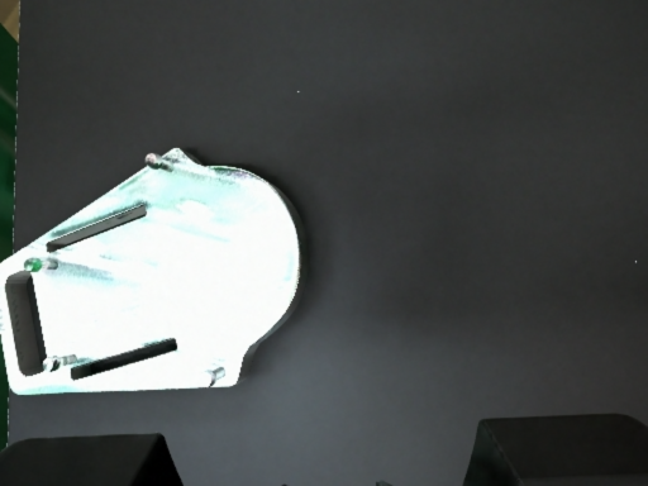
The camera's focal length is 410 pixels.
**What's the camera's distance to the spot at pixel (268, 236)?**
Roughly 29.5 cm.

**What's the camera's distance to the white plate @ (248, 249)?**
Roughly 29.8 cm.

**What's the camera's distance to the spot at pixel (292, 429)?**
Roughly 30.2 cm.

**What's the camera's distance to the spot at pixel (95, 110)?**
Roughly 36.9 cm.

**What's the camera's distance to the spot at pixel (152, 406)?**
Roughly 33.2 cm.

**What's the camera's distance to the spot at pixel (260, 71)?**
Roughly 33.1 cm.

**Please tell me the depth of the spot at pixel (225, 432) as seen from the camera.**
Roughly 31.5 cm.

**Does the spot at pixel (187, 142) lie beyond 80 cm of the camera?**
No.

